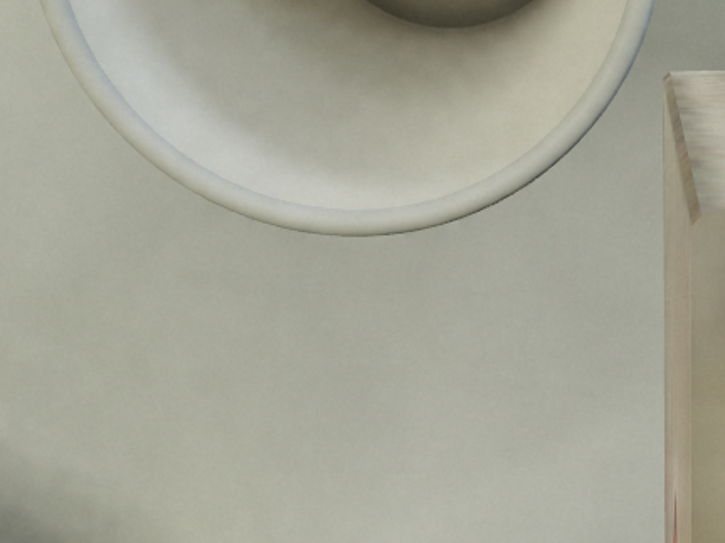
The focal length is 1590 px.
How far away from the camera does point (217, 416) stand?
0.373 meters

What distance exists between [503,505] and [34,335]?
0.369 feet

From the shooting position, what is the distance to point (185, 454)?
1.237ft

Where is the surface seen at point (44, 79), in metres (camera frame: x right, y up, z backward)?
(-0.068, 0.042, -0.356)

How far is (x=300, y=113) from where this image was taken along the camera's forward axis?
264 millimetres

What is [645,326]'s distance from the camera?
13.73 inches

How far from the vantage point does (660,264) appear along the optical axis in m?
0.344

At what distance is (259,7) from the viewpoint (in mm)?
287

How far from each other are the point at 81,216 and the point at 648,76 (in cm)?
12.9

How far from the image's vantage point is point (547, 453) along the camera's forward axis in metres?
0.361

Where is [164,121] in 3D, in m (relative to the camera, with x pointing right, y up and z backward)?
(-0.028, 0.022, -0.236)

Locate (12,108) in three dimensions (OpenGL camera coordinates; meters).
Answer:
(-0.075, 0.036, -0.359)

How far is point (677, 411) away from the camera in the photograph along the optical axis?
155mm

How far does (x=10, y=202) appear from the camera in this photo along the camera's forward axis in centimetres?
36.6
